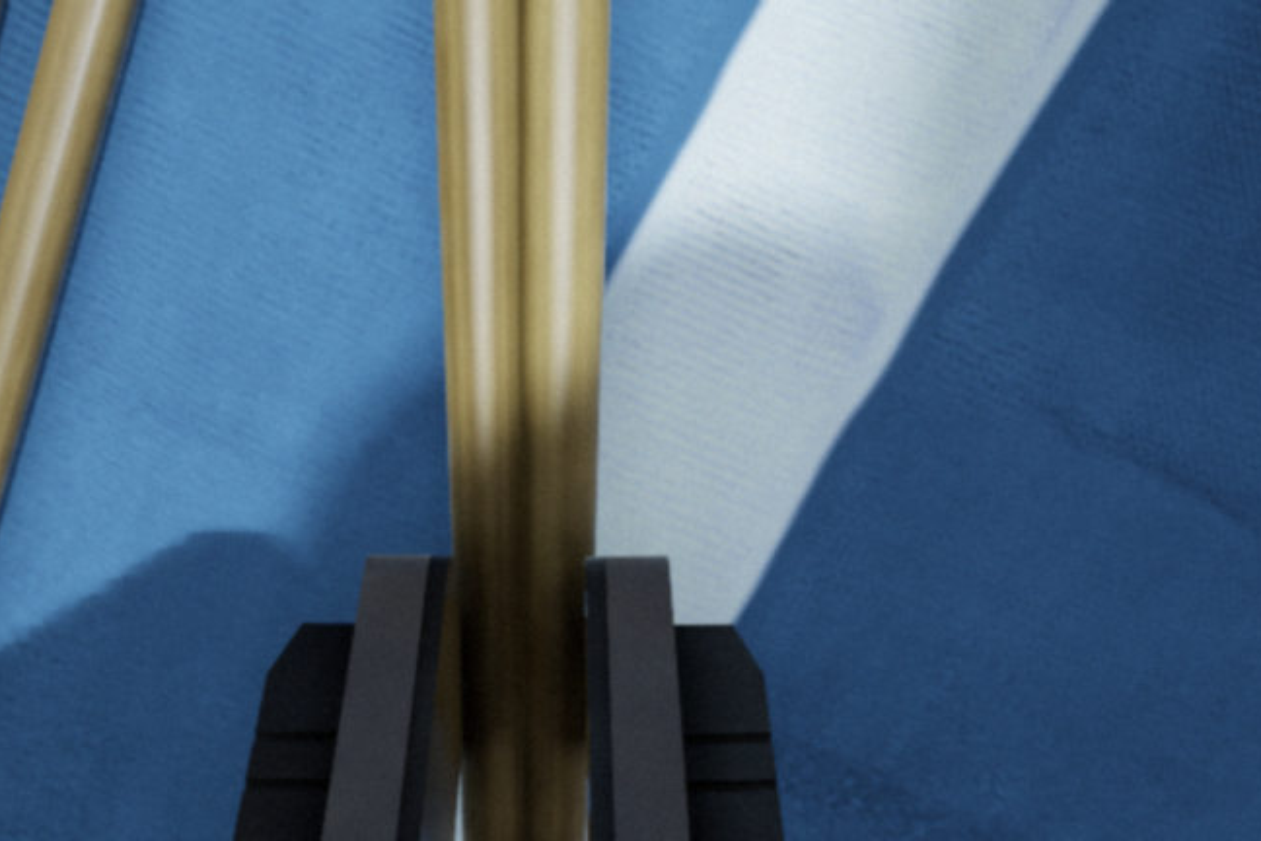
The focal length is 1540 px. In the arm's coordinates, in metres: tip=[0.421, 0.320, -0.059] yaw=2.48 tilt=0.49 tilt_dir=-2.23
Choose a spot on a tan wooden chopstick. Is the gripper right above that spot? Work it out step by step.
Tan wooden chopstick: pixel (481, 37)
Spot straight below the gripper: (524, 654)
Offset right in the image ~ -0.003 m
Offset up in the image ~ 0.052 m
Image right, in the arm's axes = (cos(yaw), sin(yaw)) = (cos(2.48), sin(2.48)) = (-0.789, 0.614)
Image up, in the arm's axes = (-sin(yaw), cos(yaw)) = (-0.614, -0.789)
Move = offset right * image right + offset up * image up = -0.003 * (-0.789, 0.614) + 0.052 * (-0.614, -0.789) = (-0.030, -0.043) m
Goal = tip + move = (0.421, 0.320) + (-0.030, -0.043) = (0.391, 0.277) m
Length of the move = sqrt((-0.030)**2 + (-0.043)**2) = 0.052 m
Lined up (within 0.02 m)? 0.052 >= 0.02, so no
